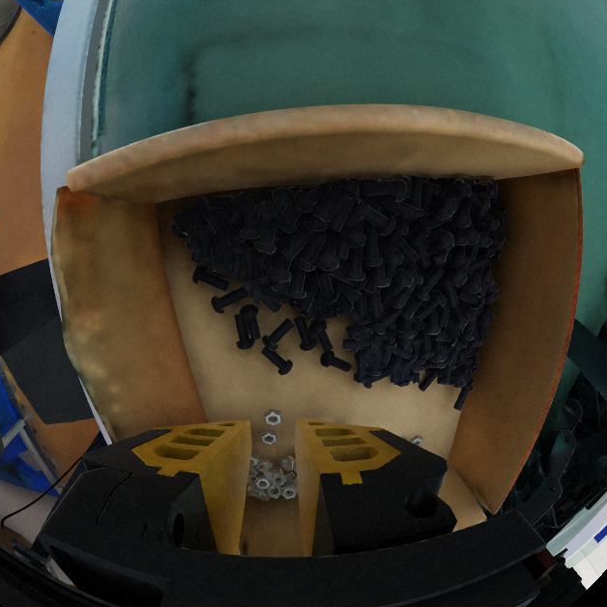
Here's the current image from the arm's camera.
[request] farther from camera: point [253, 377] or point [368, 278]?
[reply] point [253, 377]
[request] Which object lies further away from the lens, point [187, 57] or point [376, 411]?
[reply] point [376, 411]
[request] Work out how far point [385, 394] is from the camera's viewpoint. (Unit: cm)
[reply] 12.1 cm
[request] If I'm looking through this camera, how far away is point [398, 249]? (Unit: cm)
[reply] 8.7 cm
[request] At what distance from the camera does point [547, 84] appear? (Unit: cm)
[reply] 8.5 cm
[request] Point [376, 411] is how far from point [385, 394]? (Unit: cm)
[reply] 0.9 cm
